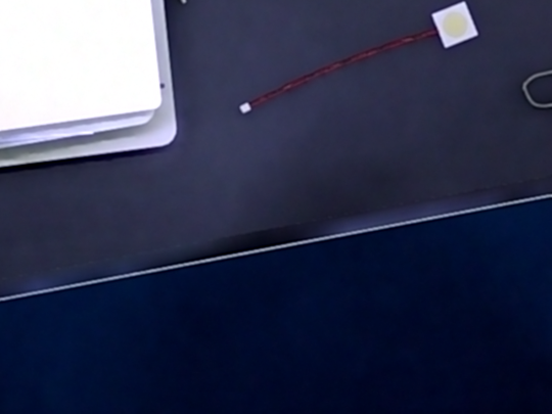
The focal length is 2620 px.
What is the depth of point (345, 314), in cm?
212.0
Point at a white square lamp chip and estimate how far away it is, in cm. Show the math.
Position in the image: (452, 26)
Opposite edges: (448, 8), (461, 40)
Apparent size = sqrt((461 - 448)^2 + (40 - 8)^2) = 35 px
True size: about 1.8 cm
Depth = focal length * true size / apparent size = 2620 * 1.8 / 35 = 134.7 cm
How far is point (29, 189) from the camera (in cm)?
135.2
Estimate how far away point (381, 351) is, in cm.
212.1
